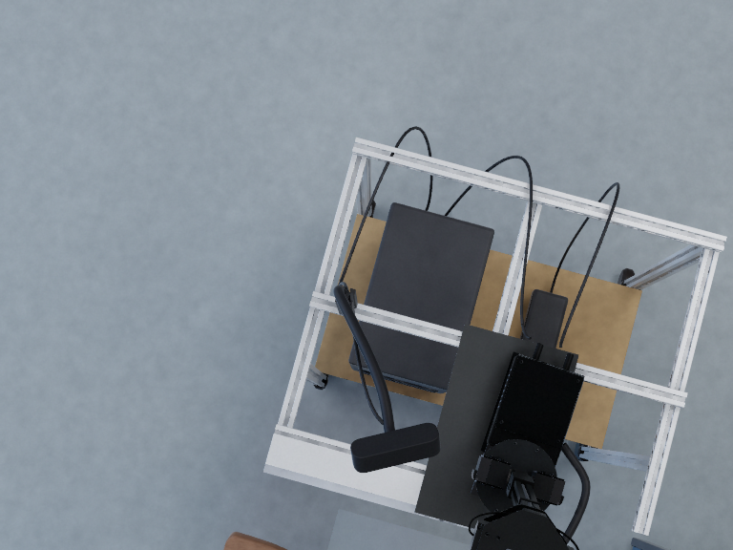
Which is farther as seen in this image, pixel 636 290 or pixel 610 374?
pixel 636 290

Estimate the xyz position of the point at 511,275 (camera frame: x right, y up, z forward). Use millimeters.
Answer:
(190, -1, 1898)

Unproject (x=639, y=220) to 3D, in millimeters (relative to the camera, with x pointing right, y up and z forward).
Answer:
(357, 72, 1890)

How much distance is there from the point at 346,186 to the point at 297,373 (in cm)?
25.5

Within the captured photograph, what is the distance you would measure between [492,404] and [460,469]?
3.65 inches

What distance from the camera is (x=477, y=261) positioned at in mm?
2149

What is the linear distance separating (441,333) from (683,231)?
0.344 m

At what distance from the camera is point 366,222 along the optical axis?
2.459 metres

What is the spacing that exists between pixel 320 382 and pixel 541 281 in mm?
421

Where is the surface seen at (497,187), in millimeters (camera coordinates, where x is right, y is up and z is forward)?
(171, 114, 1889)

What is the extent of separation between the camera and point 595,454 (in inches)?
94.00

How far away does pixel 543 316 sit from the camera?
2.404 metres

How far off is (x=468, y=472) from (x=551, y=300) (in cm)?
62.4

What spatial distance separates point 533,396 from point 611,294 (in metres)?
0.680

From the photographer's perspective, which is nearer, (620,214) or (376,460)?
(376,460)

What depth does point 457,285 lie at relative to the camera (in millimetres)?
2145

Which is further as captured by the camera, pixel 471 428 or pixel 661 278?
pixel 661 278

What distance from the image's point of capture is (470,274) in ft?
7.043

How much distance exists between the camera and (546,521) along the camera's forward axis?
1452mm

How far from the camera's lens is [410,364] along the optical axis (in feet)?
7.003

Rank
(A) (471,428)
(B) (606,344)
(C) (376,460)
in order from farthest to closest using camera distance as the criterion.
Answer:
1. (B) (606,344)
2. (A) (471,428)
3. (C) (376,460)

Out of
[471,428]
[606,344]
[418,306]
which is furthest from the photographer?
[606,344]

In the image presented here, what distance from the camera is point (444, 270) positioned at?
2.148 metres
